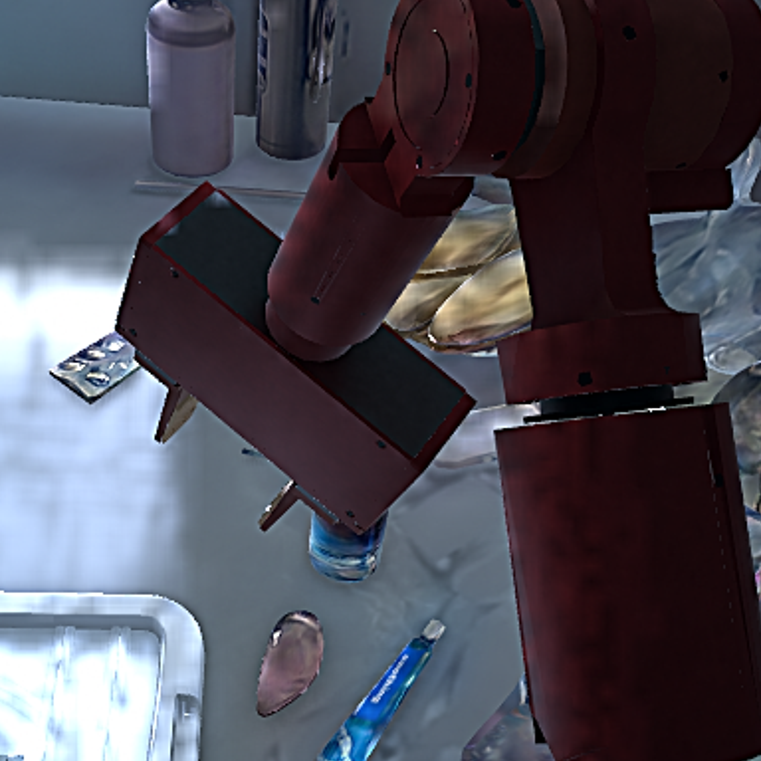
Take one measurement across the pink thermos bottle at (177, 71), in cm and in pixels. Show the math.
Real size ≈ 7.4 cm
Opposite edges: (148, 71), (233, 71)
Size in the image = 233 − 148 = 85 px
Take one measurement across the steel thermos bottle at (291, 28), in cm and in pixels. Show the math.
Real size ≈ 6.6 cm
Opposite edges: (259, 26), (334, 31)
Size in the image = √((334 − 259)² + (31 − 26)²) = 75 px
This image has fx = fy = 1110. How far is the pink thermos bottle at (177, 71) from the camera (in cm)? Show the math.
Distance = focal length × real size / size in the image = 1110 × 7.4 / 85 = 96.6 cm
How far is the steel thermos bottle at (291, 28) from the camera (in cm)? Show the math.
Distance = focal length × real size / size in the image = 1110 × 6.6 / 75 = 97.7 cm
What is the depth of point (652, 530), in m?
0.285
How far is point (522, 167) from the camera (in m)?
0.320
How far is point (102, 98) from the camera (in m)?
1.114
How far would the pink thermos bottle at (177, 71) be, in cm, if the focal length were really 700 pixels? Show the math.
Distance = focal length × real size / size in the image = 700 × 7.4 / 85 = 60.9 cm
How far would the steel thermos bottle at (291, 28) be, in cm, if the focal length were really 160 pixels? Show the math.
Distance = focal length × real size / size in the image = 160 × 6.6 / 75 = 14.1 cm
